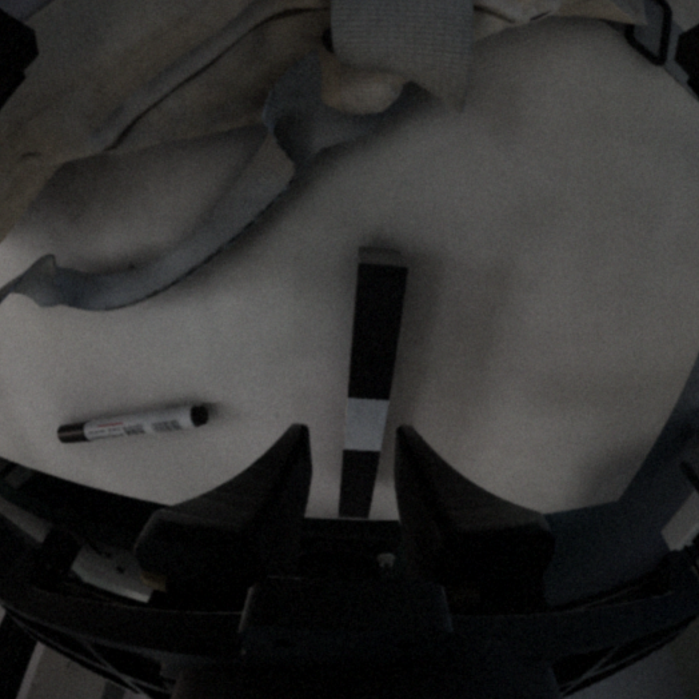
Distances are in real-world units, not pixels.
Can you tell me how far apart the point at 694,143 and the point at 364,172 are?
186mm

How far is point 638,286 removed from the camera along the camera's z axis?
0.476 feet

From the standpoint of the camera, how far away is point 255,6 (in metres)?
0.07

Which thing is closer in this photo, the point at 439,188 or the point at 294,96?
the point at 294,96

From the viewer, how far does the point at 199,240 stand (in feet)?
0.43

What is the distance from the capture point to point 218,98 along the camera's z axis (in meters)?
0.10

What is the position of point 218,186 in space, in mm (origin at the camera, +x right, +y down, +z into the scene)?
(-56, -69, 133)

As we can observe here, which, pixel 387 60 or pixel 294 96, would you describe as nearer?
pixel 387 60

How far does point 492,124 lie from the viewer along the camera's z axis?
11.7 centimetres

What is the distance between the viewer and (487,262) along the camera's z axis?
146 mm

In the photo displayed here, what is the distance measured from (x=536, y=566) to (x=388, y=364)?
0.09 m

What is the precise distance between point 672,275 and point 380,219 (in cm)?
17.1

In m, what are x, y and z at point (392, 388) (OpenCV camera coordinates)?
(0.022, 0.020, 0.179)

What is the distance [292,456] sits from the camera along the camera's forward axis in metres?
0.09

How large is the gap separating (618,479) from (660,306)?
0.15 meters

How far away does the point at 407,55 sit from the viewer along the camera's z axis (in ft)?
0.24

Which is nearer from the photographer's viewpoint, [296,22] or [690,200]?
[296,22]
